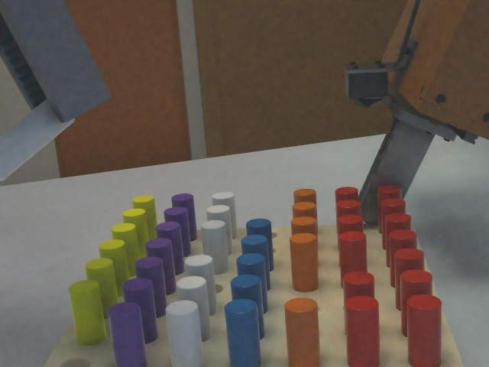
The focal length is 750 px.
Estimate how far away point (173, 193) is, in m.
0.642
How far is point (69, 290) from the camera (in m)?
0.359
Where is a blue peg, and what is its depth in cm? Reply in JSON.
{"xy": [236, 331], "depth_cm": 32.4}
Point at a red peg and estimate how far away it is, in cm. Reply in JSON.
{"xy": [361, 339], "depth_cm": 31.9}
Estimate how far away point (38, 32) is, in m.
0.296
